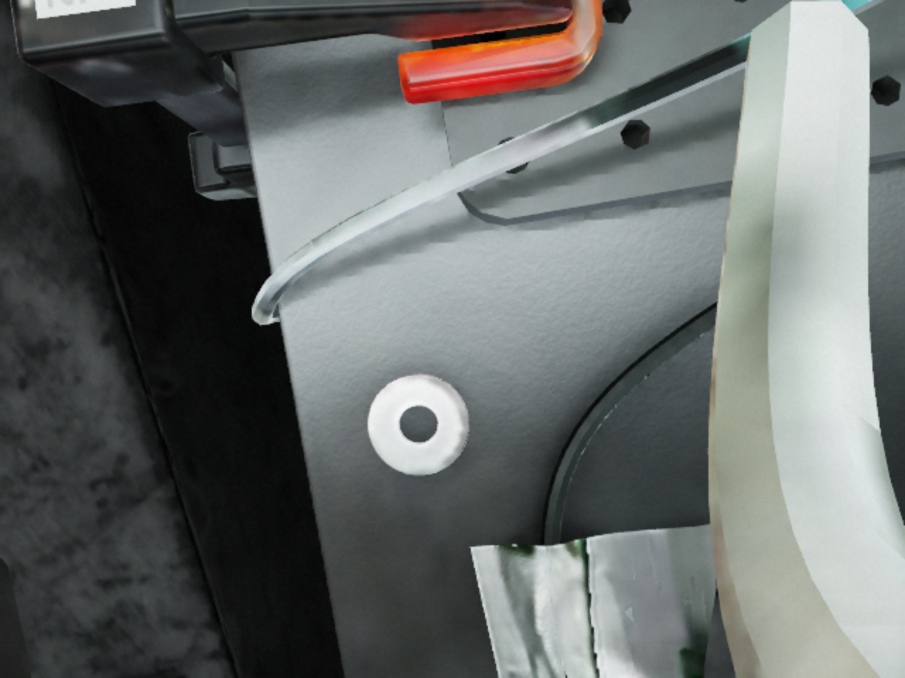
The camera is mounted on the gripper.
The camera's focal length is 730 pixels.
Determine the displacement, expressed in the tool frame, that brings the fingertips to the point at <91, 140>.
8.7 cm to the left, 5.1 cm up, 11.6 cm forward.
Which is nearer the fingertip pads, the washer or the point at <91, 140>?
The washer.
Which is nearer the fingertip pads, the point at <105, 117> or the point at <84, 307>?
The point at <84, 307>.
